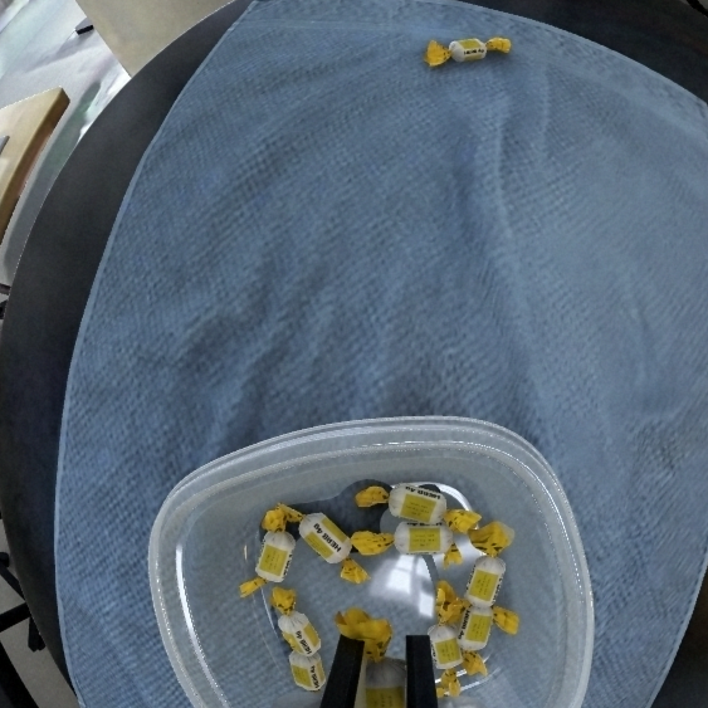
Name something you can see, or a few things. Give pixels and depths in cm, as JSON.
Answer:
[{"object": "wrapped candy", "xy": [389, 687], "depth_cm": 7.7}]

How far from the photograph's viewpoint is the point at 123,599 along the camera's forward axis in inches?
6.90

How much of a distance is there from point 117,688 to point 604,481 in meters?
0.34

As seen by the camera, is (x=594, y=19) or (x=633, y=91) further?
(x=594, y=19)

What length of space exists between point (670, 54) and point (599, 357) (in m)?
0.34

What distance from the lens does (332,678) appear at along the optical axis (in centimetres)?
6.9

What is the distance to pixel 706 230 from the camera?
18.0cm

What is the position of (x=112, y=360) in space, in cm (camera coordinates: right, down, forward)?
(-13.7, 0.1, 19.6)

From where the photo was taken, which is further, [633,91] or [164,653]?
[633,91]

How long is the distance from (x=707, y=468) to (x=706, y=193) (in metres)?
0.19

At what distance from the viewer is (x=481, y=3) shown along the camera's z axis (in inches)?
9.03

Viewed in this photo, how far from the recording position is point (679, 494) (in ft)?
0.52

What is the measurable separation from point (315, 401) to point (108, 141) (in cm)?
25.8

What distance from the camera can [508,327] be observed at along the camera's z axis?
0.18 m

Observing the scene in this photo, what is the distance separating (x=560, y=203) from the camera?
0.19 meters

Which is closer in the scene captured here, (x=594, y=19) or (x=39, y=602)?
(x=39, y=602)

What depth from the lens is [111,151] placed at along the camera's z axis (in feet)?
0.76

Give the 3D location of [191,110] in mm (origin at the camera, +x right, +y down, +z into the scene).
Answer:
(-114, -166, 221)
